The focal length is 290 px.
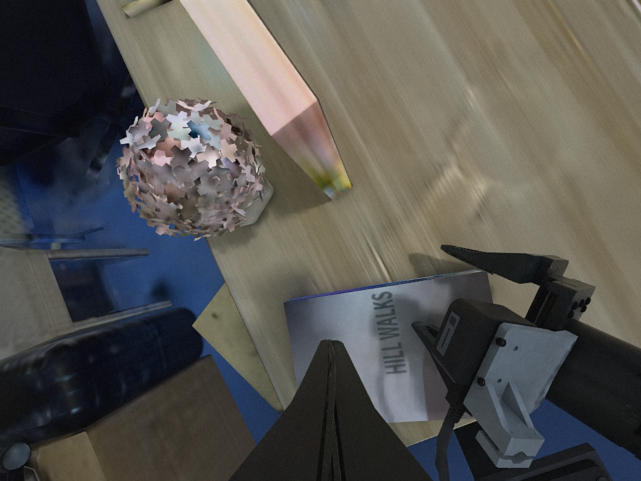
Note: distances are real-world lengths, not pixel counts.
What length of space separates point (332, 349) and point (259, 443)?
0.039 meters

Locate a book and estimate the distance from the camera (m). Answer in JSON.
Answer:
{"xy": [241, 52], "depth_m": 0.150}

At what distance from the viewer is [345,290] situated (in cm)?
35.0

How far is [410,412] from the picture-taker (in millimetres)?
306

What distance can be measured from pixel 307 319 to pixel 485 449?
0.215m

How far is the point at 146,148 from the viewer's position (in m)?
0.232

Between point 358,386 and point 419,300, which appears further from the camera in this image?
point 419,300

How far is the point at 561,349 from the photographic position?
0.497 ft

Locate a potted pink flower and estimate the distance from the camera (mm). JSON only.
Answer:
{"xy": [171, 163], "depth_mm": 216}

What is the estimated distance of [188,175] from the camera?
0.219m

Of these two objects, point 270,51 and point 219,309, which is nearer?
point 270,51

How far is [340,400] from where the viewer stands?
60 mm

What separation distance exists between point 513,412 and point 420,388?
175 mm

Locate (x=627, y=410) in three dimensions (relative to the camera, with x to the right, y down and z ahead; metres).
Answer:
(0.162, 0.090, 0.152)

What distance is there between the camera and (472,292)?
0.297 meters

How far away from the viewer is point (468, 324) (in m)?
0.150

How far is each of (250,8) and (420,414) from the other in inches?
14.58

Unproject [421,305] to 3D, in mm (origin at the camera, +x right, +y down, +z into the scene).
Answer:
(108, 70, 308)

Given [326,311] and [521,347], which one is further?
[326,311]
